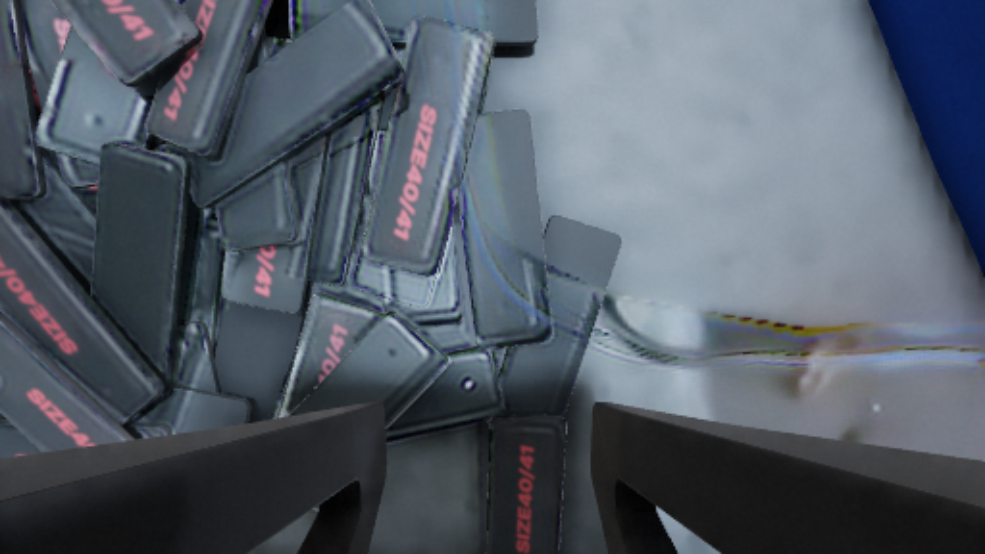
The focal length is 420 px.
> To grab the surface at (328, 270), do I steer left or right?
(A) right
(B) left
B
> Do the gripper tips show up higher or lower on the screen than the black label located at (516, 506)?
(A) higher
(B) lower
A
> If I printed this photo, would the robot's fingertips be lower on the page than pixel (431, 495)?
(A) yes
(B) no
B
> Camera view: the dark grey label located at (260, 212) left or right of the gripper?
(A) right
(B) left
B
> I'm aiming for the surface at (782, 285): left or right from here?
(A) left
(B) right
B
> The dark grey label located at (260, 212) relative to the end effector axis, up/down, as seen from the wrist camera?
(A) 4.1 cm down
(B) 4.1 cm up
B
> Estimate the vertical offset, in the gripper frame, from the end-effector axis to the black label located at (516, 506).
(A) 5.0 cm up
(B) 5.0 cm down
B
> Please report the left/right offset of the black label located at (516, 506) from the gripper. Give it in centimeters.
0.8 cm to the right
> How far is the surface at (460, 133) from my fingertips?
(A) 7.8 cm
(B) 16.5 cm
A
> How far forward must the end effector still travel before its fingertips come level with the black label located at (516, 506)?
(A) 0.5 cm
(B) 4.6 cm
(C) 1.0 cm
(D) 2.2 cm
B
